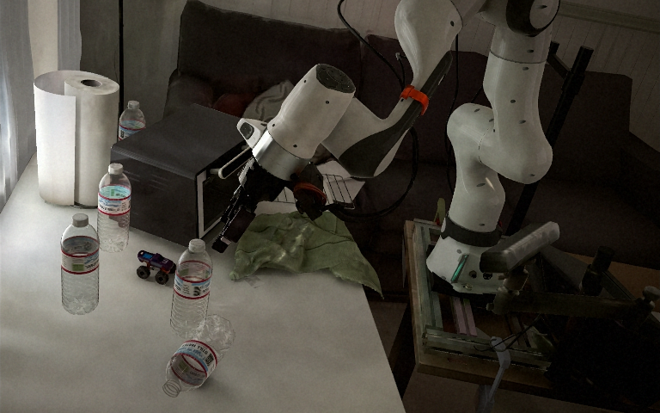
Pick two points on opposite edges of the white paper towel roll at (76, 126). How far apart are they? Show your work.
True size ≈ 30.5 cm
Endpoints: (76, 70), (76, 202)
Size in pixels = 202 - 70 = 132 px
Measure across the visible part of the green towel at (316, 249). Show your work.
True size ≈ 29.6 cm
Endpoints: (239, 240), (364, 256)
Size in pixels = √((364 - 239)² + (256 - 240)²) = 126 px
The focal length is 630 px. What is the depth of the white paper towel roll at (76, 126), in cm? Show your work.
Distance from the camera = focal length × true size / size in pixels = 630 × 30.5 / 132 = 145.6 cm
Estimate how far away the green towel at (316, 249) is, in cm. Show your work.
Distance from the camera = focal length × true size / size in pixels = 630 × 29.6 / 126 = 148.0 cm
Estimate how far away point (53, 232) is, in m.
1.36
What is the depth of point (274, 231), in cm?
149.0
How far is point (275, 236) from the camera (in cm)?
148.6
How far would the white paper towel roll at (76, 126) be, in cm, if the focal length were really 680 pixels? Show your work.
Distance from the camera = focal length × true size / size in pixels = 680 × 30.5 / 132 = 157.1 cm
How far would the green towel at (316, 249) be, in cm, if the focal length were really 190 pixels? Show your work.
Distance from the camera = focal length × true size / size in pixels = 190 × 29.6 / 126 = 44.6 cm
